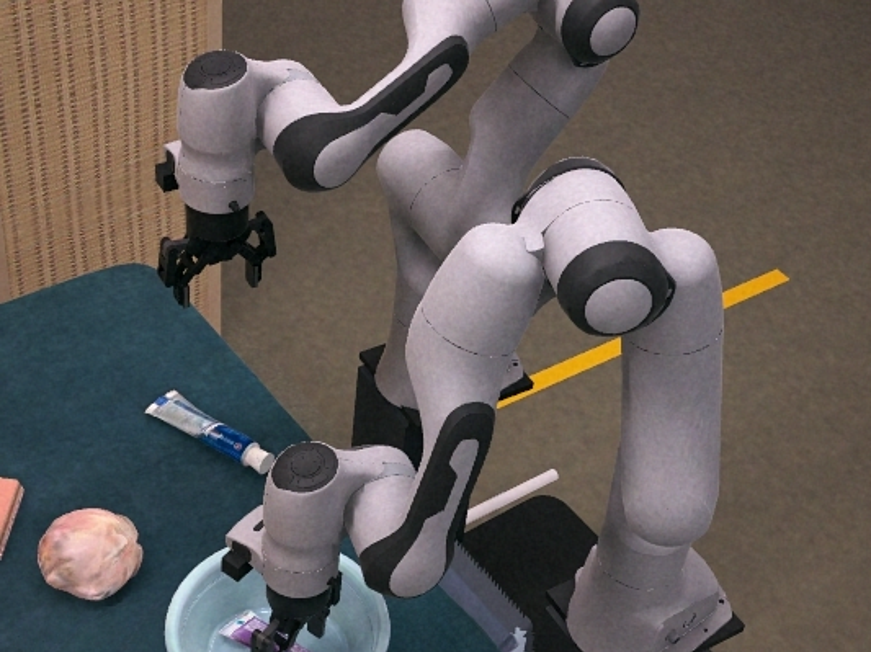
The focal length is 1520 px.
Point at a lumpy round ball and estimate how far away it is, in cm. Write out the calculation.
Pixel: (75, 554)
Endpoints: (39, 553), (142, 553)
Apparent span = 142 − 39 = 103 px
True span ≈ 12.3 cm
Distance from the camera = focal length × true span / apparent span = 1520 × 12.3 / 103 = 181.5 cm
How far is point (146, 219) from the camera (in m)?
2.973
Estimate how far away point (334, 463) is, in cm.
162.9
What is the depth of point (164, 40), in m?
2.741
